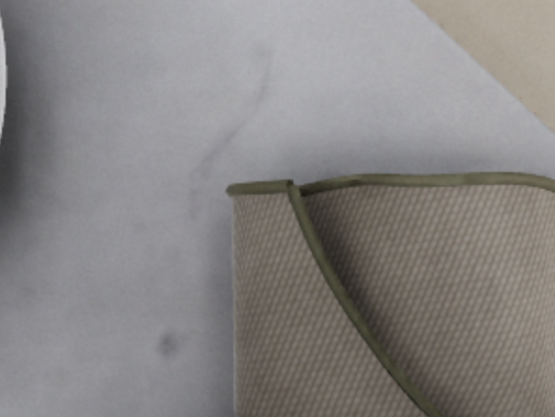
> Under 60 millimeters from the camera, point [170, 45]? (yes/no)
no
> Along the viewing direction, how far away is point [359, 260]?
The depth of point [359, 260] is 79 millimeters.
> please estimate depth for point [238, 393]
In this image, the depth of point [238, 393] is roughly 83 millimeters.
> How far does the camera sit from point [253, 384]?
The z-distance from the camera to point [253, 384] is 80 millimeters.
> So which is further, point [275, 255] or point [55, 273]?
Comparing how far point [275, 255] and point [55, 273] are from the camera, the farther is point [55, 273].
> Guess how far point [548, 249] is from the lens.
Along the camera's viewing axis, point [548, 249] is 72 millimeters out.
